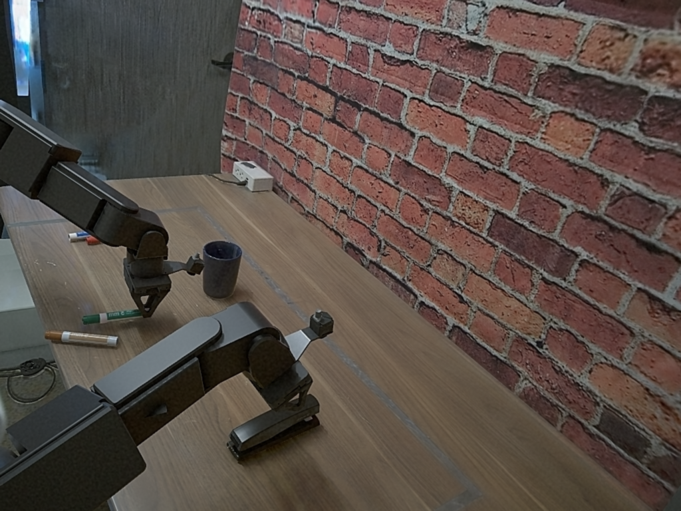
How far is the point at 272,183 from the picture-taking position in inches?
67.35

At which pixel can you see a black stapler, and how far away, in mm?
[278,426], 847 mm

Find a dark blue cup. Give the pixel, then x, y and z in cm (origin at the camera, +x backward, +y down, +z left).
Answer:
(224, 258), at (-119.8, 0.7, 25.4)

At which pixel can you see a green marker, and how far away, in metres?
(106, 317), 1.011 metres

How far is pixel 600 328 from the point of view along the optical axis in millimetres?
931

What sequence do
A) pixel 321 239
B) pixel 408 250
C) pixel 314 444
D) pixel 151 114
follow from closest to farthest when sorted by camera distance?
1. pixel 314 444
2. pixel 408 250
3. pixel 321 239
4. pixel 151 114

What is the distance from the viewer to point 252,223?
1.508 meters

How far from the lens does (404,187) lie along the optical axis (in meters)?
1.260

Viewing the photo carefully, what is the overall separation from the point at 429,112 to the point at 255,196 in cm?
67.9

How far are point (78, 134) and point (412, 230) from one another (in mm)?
2036

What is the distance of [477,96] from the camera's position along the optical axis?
41.96 inches

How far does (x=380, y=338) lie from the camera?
1.163 metres

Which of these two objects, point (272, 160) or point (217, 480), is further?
point (272, 160)

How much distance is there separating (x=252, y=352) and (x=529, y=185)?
621 mm

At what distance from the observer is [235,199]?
161.6 cm

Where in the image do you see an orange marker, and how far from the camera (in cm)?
[100,340], 97.1 cm

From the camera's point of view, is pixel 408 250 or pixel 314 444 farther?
pixel 408 250

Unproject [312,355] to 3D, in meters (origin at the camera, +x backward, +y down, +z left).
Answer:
(-1.070, 0.196, 0.055)

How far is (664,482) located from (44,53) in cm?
264.7

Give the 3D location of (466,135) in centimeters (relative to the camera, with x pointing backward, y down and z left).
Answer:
(-109.9, -24.1, -25.3)

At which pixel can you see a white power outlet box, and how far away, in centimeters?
[255, 179], 166.7 centimeters

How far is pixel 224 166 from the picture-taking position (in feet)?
6.302
